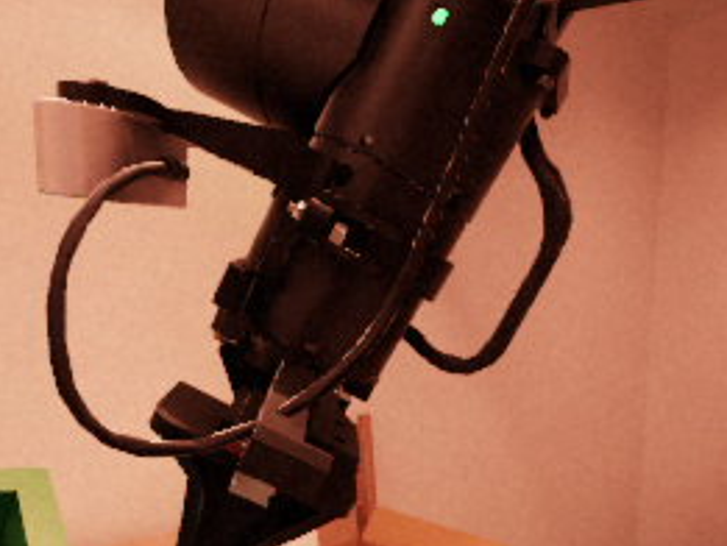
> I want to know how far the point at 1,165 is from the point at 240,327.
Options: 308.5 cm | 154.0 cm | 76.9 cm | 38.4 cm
76.9 cm
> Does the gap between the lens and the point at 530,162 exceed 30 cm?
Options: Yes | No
No
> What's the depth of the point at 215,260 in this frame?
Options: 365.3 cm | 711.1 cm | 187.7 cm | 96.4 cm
96.4 cm
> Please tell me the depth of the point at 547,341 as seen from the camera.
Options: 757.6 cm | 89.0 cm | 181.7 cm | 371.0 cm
181.7 cm
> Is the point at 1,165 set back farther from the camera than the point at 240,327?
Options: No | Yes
Yes
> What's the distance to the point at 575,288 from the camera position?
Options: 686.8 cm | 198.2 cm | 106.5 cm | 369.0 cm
198.2 cm
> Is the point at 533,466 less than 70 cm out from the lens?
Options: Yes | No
No
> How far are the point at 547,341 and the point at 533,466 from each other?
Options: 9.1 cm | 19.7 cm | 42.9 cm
42.9 cm
